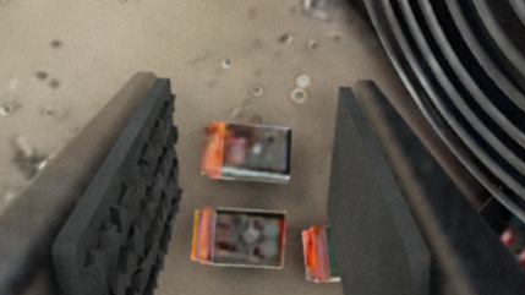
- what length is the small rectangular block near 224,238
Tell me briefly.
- In real life, the small rectangular block near 224,238 is about 1.9 cm long.
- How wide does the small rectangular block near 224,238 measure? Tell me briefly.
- Edge to edge, the small rectangular block near 224,238 spans 1.2 cm.
